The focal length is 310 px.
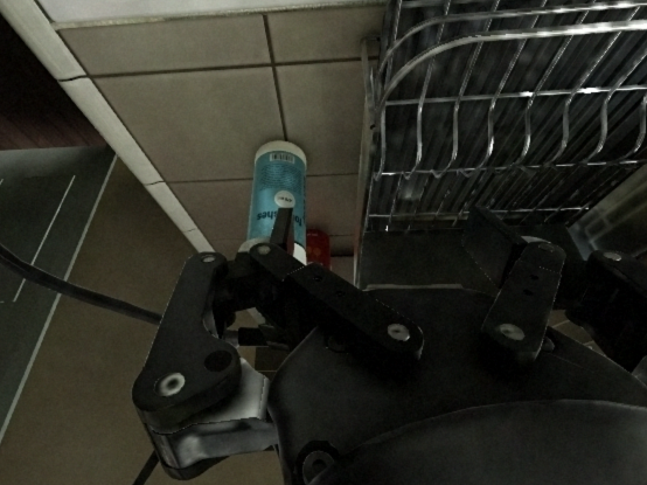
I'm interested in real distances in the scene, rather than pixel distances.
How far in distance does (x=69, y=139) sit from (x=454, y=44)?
1923mm

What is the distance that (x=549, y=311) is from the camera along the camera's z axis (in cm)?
8.1

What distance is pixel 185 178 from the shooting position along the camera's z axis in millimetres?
410

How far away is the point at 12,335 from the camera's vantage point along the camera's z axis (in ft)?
3.526

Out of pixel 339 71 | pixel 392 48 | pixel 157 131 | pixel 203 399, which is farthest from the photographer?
pixel 157 131

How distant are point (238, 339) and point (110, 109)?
307 millimetres

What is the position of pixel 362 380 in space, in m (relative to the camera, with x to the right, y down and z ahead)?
(0.008, 0.030, 0.070)

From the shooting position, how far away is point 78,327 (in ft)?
3.566

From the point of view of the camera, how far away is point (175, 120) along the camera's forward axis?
0.329 meters

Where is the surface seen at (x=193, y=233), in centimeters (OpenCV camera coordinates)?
(-22.7, -1.7, 53.2)

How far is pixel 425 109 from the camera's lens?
30.7cm

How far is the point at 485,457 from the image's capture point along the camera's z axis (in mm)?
35

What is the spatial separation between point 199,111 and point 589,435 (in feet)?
1.190

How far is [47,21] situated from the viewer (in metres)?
0.239

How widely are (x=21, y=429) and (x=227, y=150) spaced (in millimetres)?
1213

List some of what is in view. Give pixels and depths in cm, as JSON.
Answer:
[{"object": "dish rack", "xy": [638, 226], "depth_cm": 36.3}]

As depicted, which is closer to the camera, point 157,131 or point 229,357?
point 229,357

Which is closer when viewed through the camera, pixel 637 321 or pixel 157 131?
pixel 637 321
